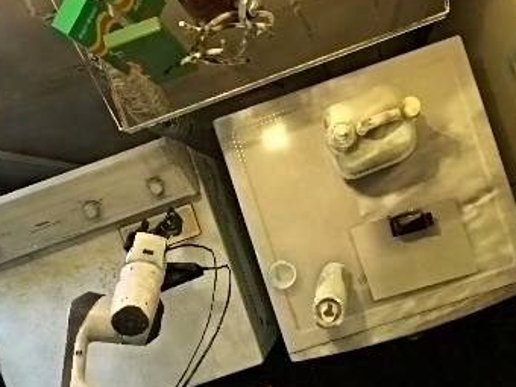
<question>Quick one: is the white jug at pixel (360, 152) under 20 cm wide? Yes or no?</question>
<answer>Yes</answer>
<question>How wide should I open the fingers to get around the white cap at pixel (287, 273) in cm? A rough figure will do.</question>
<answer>Approximately 7 cm.</answer>
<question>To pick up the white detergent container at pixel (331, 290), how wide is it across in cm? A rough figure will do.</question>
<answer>I'd say 8 cm.</answer>
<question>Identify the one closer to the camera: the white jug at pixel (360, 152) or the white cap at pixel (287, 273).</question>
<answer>Looks like the white jug.</answer>
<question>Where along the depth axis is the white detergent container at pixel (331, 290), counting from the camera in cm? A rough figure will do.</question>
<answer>I'd say 107 cm.</answer>
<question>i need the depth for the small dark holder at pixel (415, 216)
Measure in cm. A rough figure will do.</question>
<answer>Its depth is about 116 cm.</answer>
